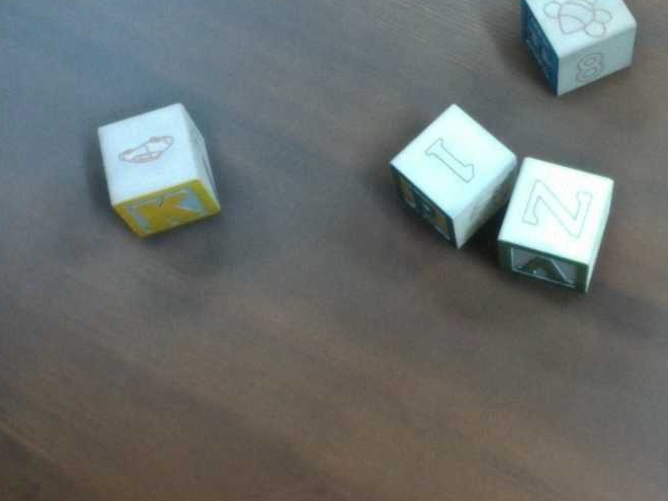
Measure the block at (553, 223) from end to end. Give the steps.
Physical size ≈ 3.1 cm
Opposite edges: (507, 210), (601, 237)
Size in the image = √((601 − 507)² + (237 − 210)²) = 98 px
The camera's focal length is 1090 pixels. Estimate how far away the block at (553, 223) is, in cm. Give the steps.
Distance from the camera = focal length × physical size / size in the image = 1090 × 3.1 / 98 = 34.5 cm
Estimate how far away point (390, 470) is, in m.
0.34
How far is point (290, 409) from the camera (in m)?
0.35
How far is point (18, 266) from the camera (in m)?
0.38
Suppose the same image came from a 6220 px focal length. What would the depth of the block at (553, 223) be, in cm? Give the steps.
Distance from the camera = focal length × physical size / size in the image = 6220 × 3.1 / 98 = 196.8 cm
